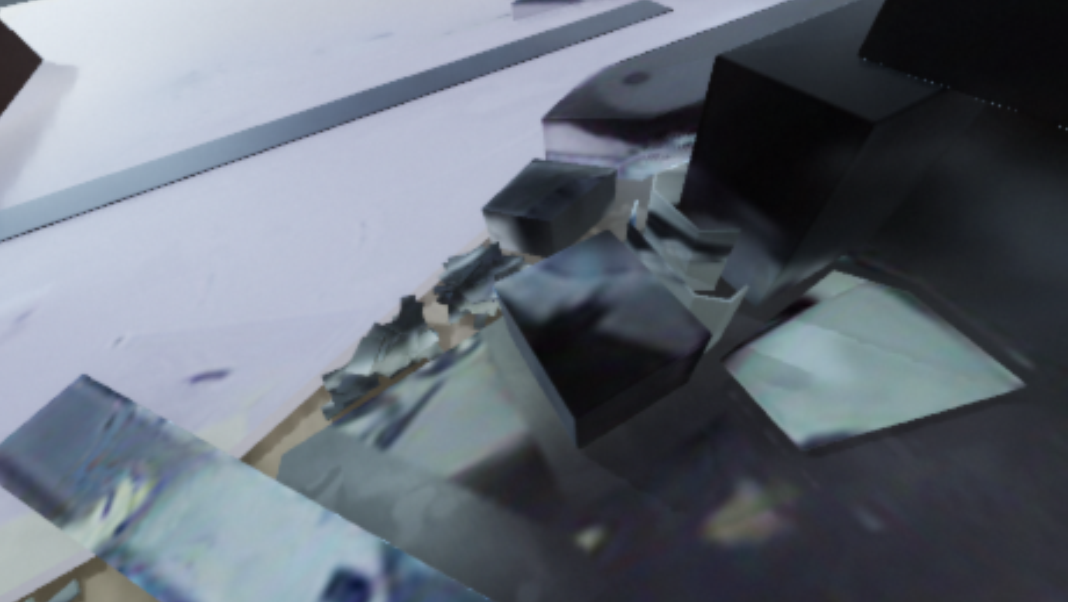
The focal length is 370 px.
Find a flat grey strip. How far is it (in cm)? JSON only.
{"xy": [398, 89], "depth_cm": 20.7}
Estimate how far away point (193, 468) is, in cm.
9.1
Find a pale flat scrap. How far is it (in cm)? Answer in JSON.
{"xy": [846, 384], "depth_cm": 8.7}
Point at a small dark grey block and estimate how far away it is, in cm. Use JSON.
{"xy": [535, 219], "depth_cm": 11.7}
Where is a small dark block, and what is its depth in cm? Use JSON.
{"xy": [614, 356], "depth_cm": 7.3}
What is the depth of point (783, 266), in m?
0.088
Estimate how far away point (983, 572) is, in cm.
6.8
